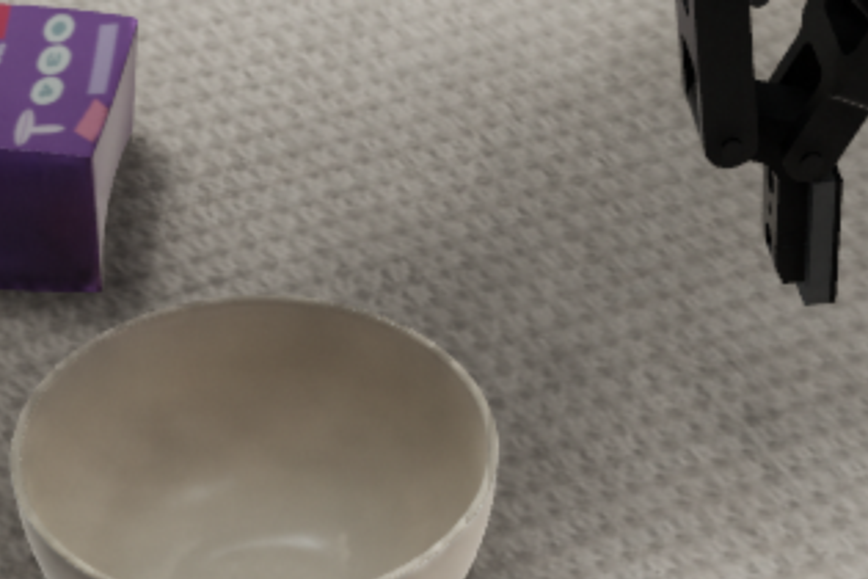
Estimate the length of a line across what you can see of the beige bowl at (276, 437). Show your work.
True size ≈ 11.5 cm
Edge pixels: (17, 496), (492, 496)
Size in pixels = 492 - 17 = 475 px
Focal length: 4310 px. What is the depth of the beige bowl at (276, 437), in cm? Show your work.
Distance from the camera = focal length * true size / size in pixels = 4310 * 11.5 / 475 = 104.3 cm
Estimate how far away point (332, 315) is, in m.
1.066
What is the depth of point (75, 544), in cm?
104.7
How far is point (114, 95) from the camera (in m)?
1.150
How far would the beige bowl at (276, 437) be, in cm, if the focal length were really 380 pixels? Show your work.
Distance from the camera = focal length * true size / size in pixels = 380 * 11.5 / 475 = 9.2 cm
